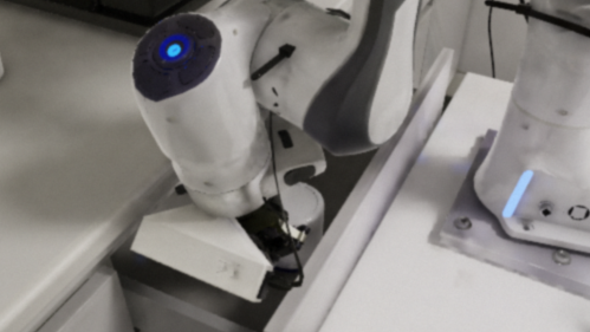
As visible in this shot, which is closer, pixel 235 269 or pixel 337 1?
pixel 235 269

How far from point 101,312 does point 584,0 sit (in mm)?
579

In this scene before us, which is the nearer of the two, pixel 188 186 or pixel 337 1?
pixel 188 186

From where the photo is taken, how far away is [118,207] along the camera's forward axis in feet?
1.823

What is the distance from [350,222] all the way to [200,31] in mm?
293

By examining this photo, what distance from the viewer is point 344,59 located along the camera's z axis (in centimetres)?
42.7

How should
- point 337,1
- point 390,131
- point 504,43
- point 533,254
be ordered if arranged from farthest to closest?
point 504,43, point 337,1, point 533,254, point 390,131

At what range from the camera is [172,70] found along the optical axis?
0.413m

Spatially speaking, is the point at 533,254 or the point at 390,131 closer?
the point at 390,131

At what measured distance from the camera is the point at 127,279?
0.656 m

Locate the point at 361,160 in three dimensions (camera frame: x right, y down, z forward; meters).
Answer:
(0.104, -0.009, 0.922)

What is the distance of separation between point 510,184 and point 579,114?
0.118 meters

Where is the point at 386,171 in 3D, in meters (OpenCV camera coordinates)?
(0.113, 0.007, 0.726)

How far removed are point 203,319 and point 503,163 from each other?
1.291 ft

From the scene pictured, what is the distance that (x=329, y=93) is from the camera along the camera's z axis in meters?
0.430

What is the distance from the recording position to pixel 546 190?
673mm

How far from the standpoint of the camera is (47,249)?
1.684 ft

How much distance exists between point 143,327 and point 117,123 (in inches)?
9.29

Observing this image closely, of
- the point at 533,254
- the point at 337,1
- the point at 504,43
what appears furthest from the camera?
the point at 504,43

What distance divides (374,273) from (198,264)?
0.250 m

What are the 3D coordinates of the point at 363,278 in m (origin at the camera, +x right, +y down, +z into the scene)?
(0.081, 0.132, 0.688)

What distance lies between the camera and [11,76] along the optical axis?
0.734 metres

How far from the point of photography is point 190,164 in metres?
0.468
